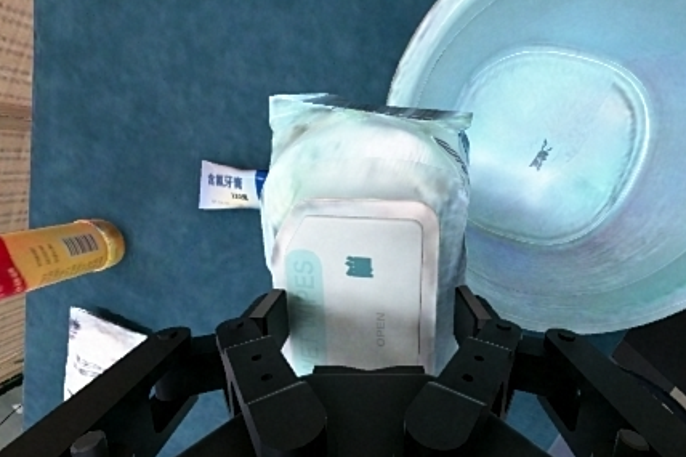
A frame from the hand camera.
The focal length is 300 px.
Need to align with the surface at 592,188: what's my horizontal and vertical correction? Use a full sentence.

The gripper is lined up with the surface at 592,188 once it moves 0.200 meters right and 0.045 meters up.

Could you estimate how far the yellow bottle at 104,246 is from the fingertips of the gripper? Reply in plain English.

Straight-line range from the fingertips to the yellow bottle at 104,246: 0.379 meters.

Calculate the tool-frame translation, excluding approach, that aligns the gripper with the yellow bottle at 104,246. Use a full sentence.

The sideways and vertical offset from the gripper's axis to the yellow bottle at 104,246 is 0.316 meters left and 0.025 meters down.

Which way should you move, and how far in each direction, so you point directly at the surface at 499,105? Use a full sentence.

The alignment correction needed for the surface at 499,105 in the gripper's frame is 0.114 meters right and 0.120 meters up.

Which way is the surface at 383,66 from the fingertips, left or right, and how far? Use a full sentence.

To line the gripper up with the surface at 383,66, it needs to move 0.009 meters right.

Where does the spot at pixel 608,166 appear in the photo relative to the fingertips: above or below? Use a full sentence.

In the photo, the spot at pixel 608,166 is above the fingertips.

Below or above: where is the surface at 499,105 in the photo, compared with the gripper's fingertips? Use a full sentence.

In the photo, the surface at 499,105 is above the gripper's fingertips.

